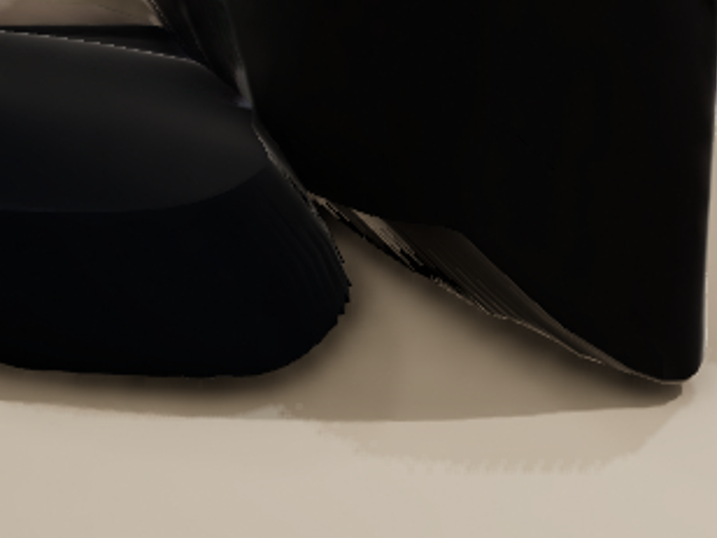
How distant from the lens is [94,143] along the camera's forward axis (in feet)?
2.615

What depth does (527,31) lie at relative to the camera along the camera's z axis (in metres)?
0.788

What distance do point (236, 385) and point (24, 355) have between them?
7.5 centimetres

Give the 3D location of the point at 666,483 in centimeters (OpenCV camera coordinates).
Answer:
(10.4, 7.2, 73.4)

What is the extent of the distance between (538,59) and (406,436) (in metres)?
0.148

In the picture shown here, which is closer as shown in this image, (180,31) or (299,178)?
(299,178)

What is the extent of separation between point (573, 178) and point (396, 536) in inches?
6.22

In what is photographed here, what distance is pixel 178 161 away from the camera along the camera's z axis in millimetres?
795

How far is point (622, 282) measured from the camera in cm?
77.4

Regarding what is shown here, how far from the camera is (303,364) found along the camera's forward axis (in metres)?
0.769

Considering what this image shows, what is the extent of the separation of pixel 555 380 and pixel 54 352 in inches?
7.04

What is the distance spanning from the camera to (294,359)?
29.88 inches

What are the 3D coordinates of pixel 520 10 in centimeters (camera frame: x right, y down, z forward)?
(5.8, -9.3, 78.9)

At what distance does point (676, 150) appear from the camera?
782mm

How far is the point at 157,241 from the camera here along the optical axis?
75.6 cm

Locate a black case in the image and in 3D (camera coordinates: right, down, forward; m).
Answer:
[40, 159], at (-0.116, -0.040, 0.781)
